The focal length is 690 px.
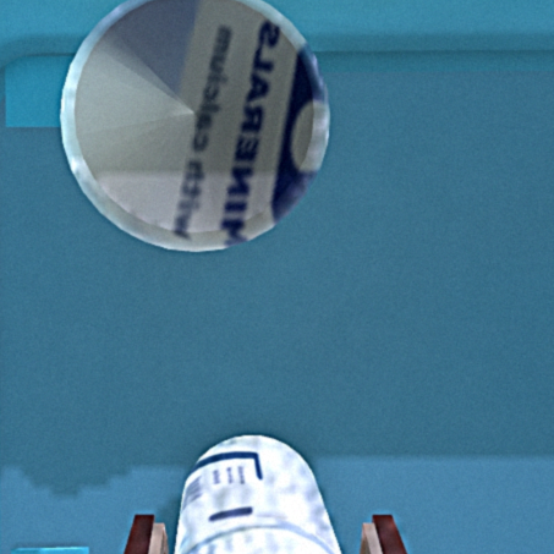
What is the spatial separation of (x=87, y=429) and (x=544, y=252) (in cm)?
14.3

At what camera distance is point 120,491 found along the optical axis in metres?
0.203

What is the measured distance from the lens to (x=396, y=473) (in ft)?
0.686

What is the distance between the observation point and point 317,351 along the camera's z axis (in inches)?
8.02

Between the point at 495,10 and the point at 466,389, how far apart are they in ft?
0.349

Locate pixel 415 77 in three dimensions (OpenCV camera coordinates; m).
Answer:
(0.040, -0.058, 0.198)

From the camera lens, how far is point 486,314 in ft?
0.678

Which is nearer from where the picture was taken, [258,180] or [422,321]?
[258,180]

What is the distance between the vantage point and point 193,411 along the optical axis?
0.203m

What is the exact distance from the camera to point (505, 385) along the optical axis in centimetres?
20.9

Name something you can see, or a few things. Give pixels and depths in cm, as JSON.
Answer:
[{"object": "white pill bottle", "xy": [213, 71], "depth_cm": 10.0}]

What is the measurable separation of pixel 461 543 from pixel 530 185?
0.107 metres

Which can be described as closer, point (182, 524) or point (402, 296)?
point (182, 524)

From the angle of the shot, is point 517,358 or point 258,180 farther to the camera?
point 517,358

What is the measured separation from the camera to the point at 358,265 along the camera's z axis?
20.2 centimetres

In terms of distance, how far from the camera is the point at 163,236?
4.10 inches

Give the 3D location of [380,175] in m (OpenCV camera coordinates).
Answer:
(0.030, -0.030, 0.200)

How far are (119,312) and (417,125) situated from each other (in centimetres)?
10.2
